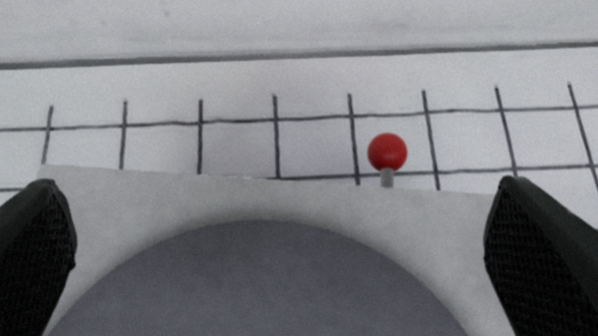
> Looking at this photo, what's the depth of pixel [560, 71]?
34.3 cm, roughly.
> What distance separates pixel [342, 121] from the camera?
That's 32.8 cm.
> Estimate the true distance between pixel [570, 71] and pixel [146, 123].
It's about 27.6 cm.
> Pixel [559, 216]: less than 4.2 cm from camera? Answer yes or no.
no
> Quick one: depth of pixel [570, 71]?
Close to 34.3 cm.
> Given pixel [146, 123] and pixel [382, 277], return the one closer to the camera.
Pixel [382, 277] is closer to the camera.
> Depth to pixel [295, 221], please.
I'd say 18.1 cm.
> How far apart are pixel [560, 71] and pixel [342, 121] in real space, point to point?
About 14.8 cm apart.
